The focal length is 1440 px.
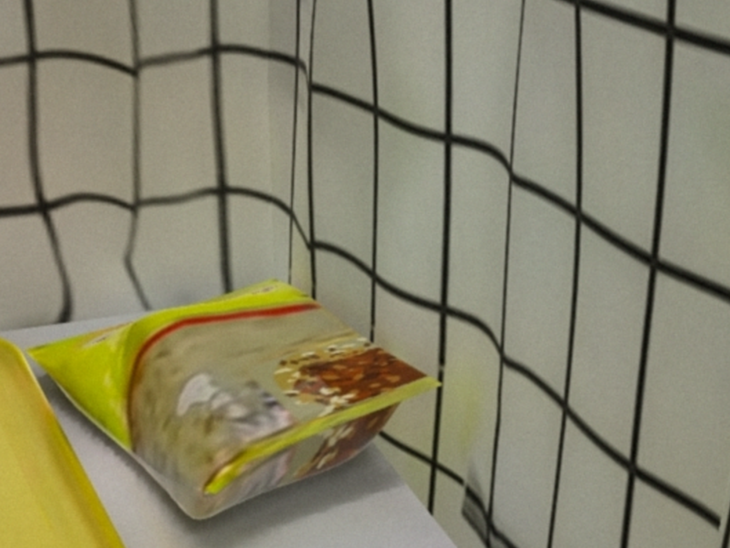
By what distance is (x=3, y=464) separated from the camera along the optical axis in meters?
0.69

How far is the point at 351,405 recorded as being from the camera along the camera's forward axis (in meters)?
0.66

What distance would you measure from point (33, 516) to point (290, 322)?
0.532 feet

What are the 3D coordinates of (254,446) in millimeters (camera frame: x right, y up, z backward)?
(-49, -76, -640)

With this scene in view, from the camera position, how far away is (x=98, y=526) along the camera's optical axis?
0.63 metres

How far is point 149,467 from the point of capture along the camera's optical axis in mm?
680

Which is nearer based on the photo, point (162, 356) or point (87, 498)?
point (87, 498)

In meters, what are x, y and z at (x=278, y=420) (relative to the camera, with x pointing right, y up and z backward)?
(-0.039, -0.066, -0.656)

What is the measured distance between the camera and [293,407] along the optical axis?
2.174ft

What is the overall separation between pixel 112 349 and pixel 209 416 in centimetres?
9.4

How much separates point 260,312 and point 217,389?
8.5 cm

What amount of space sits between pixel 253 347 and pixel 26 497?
0.410 ft

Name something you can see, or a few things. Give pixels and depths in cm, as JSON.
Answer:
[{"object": "food bag", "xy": [211, 429], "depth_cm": 64.6}]

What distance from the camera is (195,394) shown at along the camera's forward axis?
0.67 meters

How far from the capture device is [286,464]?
668 mm

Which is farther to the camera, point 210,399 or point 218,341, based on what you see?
point 218,341

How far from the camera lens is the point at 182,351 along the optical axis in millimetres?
696

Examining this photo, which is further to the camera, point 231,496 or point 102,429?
point 102,429
